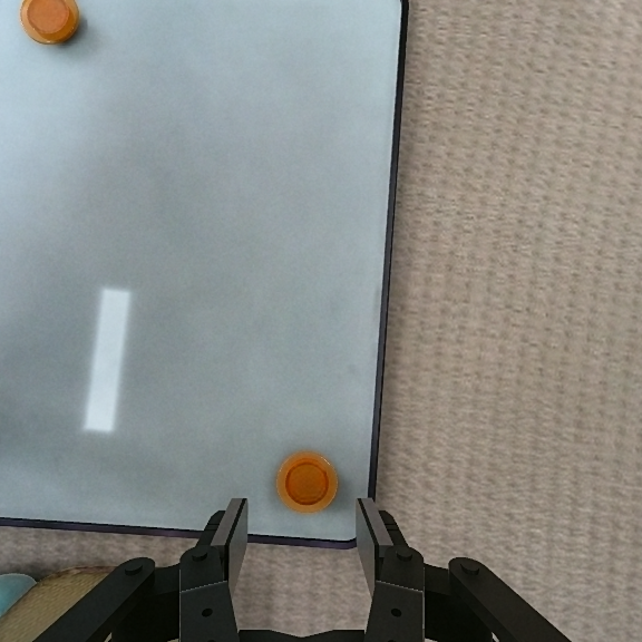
- How far back from the lens is the small orange disc @ (304, 470)?
- 16.7cm.
- What does the small orange disc @ (304, 470) measure across?
- Best guess: 3.0cm.
